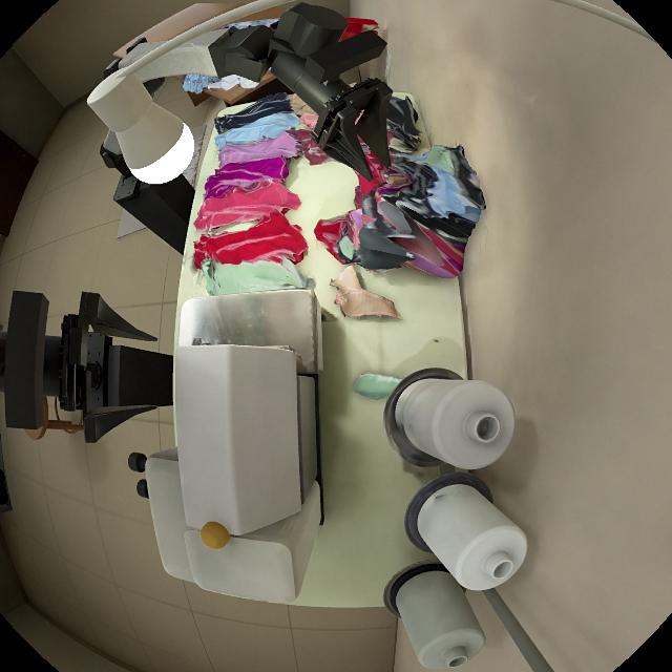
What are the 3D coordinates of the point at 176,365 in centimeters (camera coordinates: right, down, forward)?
(-15.5, 2.9, 26.4)

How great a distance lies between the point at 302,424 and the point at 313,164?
1.706 ft

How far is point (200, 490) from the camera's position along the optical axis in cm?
24.2

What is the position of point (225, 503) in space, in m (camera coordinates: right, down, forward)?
(-0.104, 0.158, 0.239)

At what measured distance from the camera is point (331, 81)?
26.1 cm

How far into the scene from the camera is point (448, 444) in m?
0.25

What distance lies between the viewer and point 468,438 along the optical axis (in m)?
0.24

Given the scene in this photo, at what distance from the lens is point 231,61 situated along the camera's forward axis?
0.24 m

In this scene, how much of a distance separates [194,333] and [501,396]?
0.41 meters

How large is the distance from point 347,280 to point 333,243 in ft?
0.27

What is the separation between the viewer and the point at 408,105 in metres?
0.55

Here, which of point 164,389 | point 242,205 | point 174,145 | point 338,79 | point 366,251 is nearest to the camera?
point 174,145

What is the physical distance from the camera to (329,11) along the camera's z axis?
0.19m

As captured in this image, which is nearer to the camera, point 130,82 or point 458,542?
point 130,82

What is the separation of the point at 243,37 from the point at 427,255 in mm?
428

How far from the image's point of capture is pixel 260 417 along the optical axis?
0.28 meters

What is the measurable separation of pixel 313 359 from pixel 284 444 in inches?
5.16

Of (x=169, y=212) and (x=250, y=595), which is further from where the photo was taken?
(x=169, y=212)

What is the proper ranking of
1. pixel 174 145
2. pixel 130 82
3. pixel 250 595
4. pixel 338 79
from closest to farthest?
1. pixel 130 82
2. pixel 174 145
3. pixel 250 595
4. pixel 338 79

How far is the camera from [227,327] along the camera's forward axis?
0.42 m

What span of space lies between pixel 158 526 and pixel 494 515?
372 millimetres

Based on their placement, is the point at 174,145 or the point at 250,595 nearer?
the point at 174,145

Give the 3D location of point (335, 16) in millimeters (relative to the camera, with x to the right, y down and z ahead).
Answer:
(-1, -355, 196)
